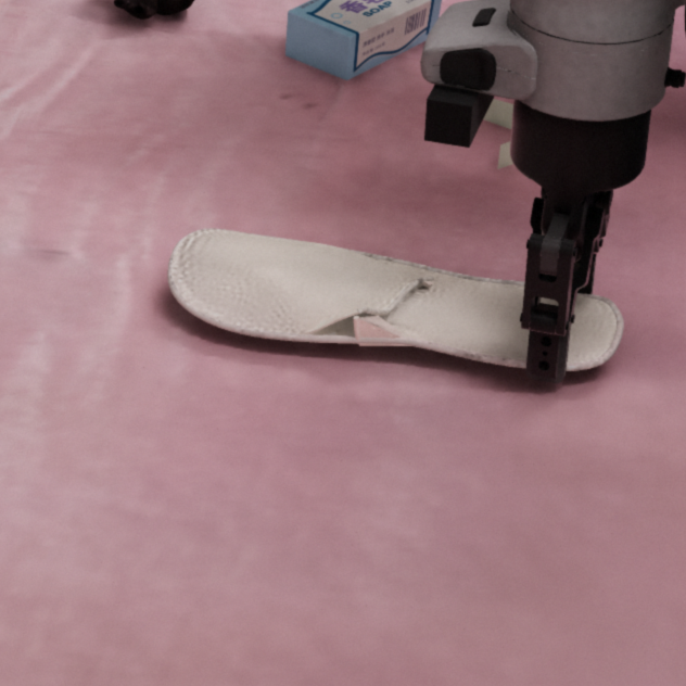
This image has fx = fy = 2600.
Is the surface at [10, 612] at a shallower depth than the white slipper near [279, 289]? Yes
Is the surface at [451, 629] at a shallower depth than the surface at [86, 220]? Yes
Is the surface at [333, 258] at a shallower depth than the surface at [516, 665]? No
Checking: how far is the surface at [297, 277] from my camera right now? 5.0ft
Depth estimate for the surface at [119, 408], please. 4.8ft
Can you estimate how far the white slipper near [279, 289] is from the surface at [451, 629]? 0.9ft
